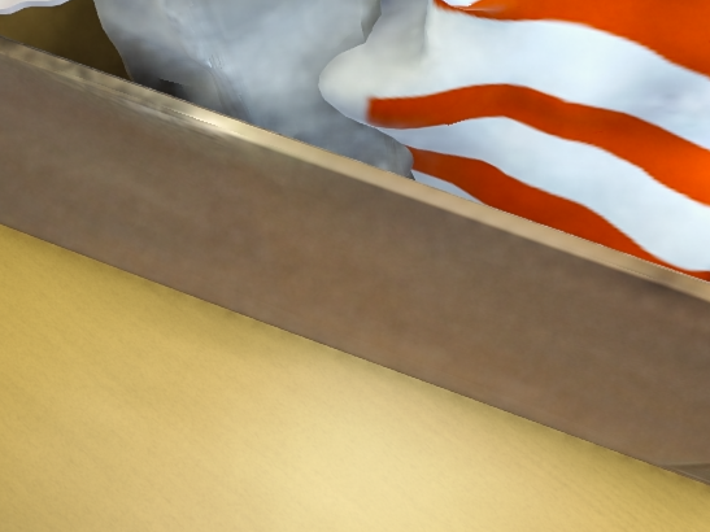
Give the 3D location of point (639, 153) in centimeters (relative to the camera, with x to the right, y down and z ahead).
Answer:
(8.0, -3.2, 21.0)

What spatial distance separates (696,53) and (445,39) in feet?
0.189

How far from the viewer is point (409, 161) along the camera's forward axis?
25.1 cm

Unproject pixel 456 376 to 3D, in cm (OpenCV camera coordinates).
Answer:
(5.0, 5.5, 37.1)

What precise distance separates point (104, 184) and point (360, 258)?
103mm

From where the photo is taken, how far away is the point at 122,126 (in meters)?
0.208

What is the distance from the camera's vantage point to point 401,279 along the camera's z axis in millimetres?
244

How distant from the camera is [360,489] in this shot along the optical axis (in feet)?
1.359

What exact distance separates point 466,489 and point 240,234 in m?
0.222

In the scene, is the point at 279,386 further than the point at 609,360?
Yes

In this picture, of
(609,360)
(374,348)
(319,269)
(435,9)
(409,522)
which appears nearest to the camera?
(435,9)

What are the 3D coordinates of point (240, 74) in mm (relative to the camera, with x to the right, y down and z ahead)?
(-30, -51, 199)

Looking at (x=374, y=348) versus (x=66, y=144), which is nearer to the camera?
(x=66, y=144)

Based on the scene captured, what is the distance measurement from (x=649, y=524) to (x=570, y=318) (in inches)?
9.67

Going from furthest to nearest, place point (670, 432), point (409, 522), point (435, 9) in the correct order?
point (409, 522) → point (670, 432) → point (435, 9)

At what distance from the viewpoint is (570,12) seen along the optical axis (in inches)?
6.42

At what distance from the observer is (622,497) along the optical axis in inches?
16.10

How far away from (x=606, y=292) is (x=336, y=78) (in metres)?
0.091

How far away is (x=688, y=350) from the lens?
0.203m

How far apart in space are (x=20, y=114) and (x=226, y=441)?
24.0 centimetres

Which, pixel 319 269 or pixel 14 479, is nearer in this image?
pixel 319 269

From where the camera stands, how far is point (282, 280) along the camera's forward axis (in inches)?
12.29

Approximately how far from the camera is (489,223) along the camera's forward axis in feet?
0.572
